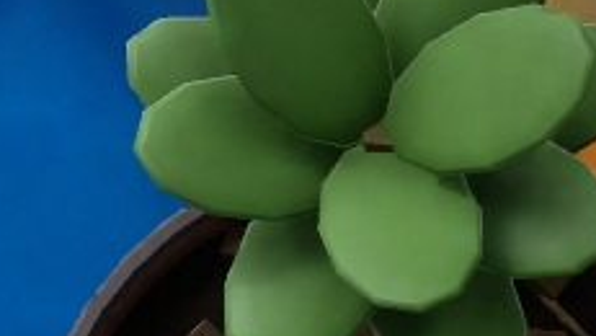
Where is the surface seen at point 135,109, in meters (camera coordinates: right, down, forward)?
(-0.034, -0.012, 0.464)

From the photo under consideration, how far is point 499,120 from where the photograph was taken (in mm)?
277

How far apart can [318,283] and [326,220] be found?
1.4 centimetres

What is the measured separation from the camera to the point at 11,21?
46.9 centimetres

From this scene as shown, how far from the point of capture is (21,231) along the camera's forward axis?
45.6 centimetres

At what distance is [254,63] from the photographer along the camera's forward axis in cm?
28.2

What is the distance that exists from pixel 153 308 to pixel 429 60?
0.088 meters

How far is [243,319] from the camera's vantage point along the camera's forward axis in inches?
11.38

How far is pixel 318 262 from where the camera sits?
295mm

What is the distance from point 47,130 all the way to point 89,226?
0.074 ft

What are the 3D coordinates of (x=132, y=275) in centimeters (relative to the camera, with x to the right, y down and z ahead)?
(-2.6, 1.7, 34.9)

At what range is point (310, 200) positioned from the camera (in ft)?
0.957

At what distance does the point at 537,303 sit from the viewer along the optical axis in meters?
0.357

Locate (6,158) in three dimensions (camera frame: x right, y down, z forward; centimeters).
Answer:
(-6.1, -0.2, 46.1)

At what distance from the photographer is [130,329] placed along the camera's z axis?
0.356m
